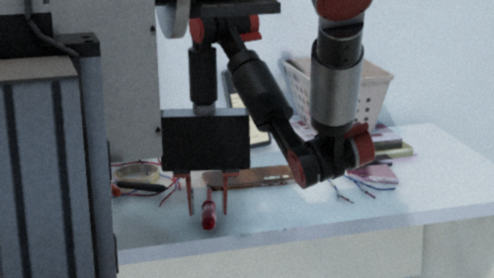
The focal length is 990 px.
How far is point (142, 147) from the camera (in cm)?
112.1
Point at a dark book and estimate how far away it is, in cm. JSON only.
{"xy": [387, 144], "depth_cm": 190.9}
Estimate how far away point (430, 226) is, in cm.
212.8
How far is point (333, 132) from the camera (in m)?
1.335
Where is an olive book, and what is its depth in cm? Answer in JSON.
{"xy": [398, 153], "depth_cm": 191.6}
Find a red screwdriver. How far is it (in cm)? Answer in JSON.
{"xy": [210, 205], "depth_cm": 164.6}
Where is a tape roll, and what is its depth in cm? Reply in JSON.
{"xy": [124, 170], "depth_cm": 182.8}
